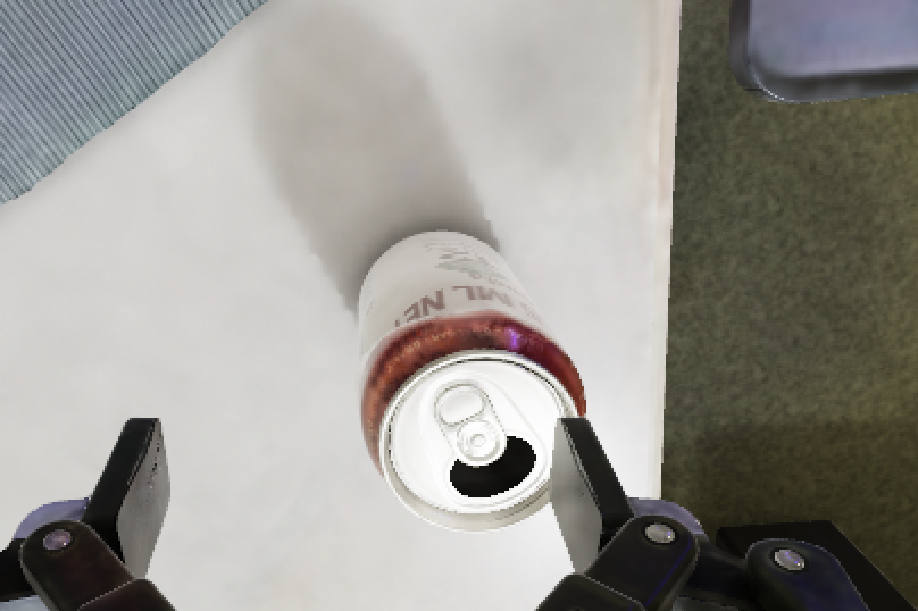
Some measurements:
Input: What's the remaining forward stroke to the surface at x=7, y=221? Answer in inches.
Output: 5.6 in.
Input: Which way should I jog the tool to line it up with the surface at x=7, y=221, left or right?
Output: Left.
